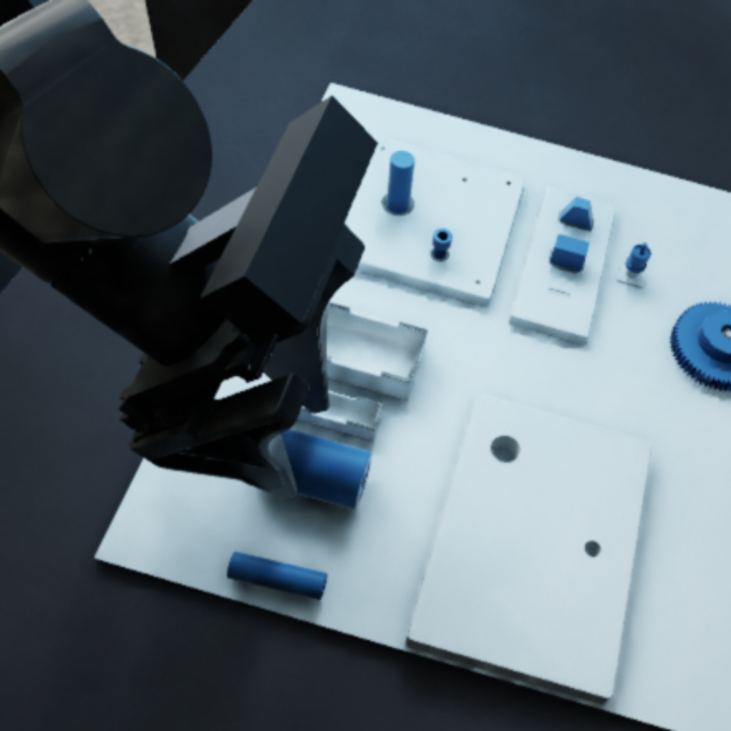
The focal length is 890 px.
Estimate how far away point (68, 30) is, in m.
0.26
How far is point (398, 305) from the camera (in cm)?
56.1
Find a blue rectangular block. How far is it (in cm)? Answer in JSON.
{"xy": [569, 247], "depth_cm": 56.7}
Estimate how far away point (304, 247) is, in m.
0.30
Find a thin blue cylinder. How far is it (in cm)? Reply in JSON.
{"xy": [295, 576], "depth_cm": 45.1}
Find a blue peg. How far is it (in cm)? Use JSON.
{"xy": [398, 176], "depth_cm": 56.0}
